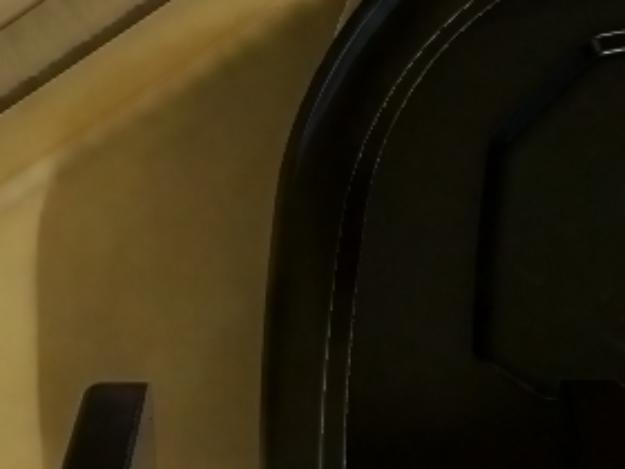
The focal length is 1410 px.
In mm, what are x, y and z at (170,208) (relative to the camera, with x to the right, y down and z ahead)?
(-19, -3, 186)

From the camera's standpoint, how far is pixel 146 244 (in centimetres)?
18.8

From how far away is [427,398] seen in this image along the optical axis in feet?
0.712

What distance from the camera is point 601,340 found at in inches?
8.58

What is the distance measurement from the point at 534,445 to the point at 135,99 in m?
0.095

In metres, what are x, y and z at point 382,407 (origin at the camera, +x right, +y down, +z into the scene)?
(0.011, 0.027, 0.215)

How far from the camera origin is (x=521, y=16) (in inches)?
7.17

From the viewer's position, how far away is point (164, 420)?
20.6 centimetres

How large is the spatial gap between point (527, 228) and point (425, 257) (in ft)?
0.050

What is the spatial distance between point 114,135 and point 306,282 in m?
0.046

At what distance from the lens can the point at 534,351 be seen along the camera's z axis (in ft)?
0.705

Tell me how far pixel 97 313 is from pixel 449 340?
54 mm

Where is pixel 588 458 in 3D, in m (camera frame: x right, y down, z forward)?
(0.026, 0.021, 0.134)

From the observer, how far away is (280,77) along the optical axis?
7.06 inches

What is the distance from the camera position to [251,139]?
0.601 ft

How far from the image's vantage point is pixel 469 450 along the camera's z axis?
22.7 centimetres

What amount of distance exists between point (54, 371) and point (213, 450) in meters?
0.030
